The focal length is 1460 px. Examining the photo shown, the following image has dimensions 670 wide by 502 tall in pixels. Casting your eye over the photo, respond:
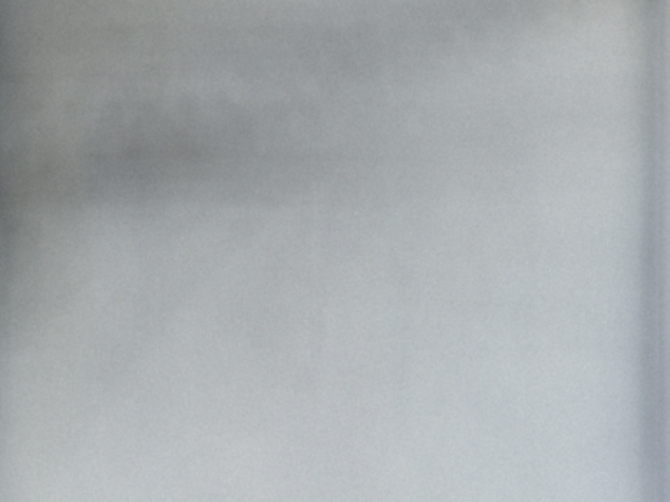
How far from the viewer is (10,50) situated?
16.1 centimetres

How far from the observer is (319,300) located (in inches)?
6.53

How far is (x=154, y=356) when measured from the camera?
0.541 ft

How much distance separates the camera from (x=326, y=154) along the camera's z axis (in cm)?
16.5

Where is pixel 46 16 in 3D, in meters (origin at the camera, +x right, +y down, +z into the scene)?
(-0.032, -0.026, 0.161)

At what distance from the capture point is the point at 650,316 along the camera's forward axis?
168 mm

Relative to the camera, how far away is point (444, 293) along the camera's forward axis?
167 millimetres

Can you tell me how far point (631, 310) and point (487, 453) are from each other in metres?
0.023

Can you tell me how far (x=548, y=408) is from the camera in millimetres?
168

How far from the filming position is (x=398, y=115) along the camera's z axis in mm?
165

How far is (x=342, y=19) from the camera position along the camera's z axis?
0.537 feet

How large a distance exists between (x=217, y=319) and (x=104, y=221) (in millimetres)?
17

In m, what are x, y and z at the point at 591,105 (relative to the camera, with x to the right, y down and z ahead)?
(0.029, -0.016, 0.166)

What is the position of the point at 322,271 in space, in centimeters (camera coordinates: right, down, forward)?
(-0.1, 0.2, 16.6)

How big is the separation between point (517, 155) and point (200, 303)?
0.129 ft
